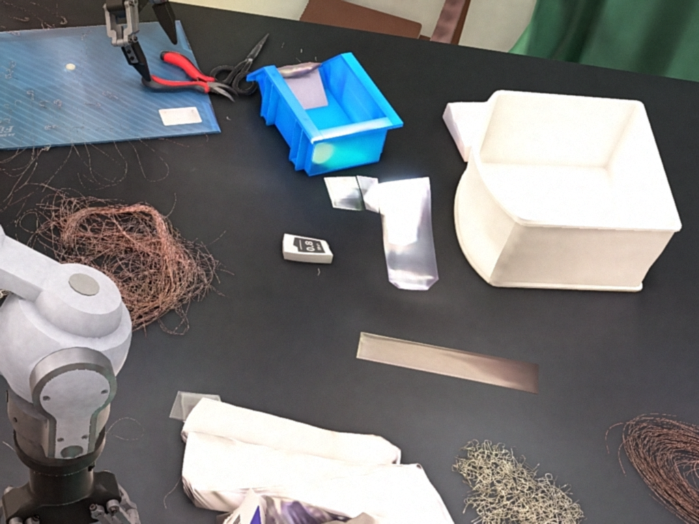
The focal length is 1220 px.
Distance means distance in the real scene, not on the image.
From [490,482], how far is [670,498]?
0.196 meters

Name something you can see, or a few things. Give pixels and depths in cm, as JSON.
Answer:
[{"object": "blue plastic crate", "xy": [346, 121], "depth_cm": 162.3}, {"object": "blue plastic folder", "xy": [47, 69], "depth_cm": 159.3}, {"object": "clear plastic packet", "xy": [414, 256], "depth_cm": 147.2}, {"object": "white tub", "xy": [588, 214], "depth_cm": 157.7}, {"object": "translucent strip", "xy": [410, 350], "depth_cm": 136.8}]

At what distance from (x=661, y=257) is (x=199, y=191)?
58.7cm

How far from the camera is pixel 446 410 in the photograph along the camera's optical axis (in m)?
1.319

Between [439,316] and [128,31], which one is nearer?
[439,316]

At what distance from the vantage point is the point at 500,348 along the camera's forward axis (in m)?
1.395

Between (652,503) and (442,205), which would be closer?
(652,503)

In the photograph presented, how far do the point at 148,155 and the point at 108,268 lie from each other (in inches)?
8.49

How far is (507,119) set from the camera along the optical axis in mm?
1567

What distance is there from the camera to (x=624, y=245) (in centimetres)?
142.8

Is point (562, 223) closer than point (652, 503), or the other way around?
point (652, 503)

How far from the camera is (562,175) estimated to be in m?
1.622

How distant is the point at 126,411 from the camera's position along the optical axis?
1248mm

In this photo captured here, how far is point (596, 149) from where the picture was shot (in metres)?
1.623

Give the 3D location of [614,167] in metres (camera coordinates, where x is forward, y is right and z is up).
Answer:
(1.623, 0.353, 0.126)

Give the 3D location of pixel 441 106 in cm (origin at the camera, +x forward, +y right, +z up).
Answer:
(168.8, 12.7, 21.6)

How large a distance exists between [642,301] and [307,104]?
0.507 metres

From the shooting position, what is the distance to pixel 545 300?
1.460 meters
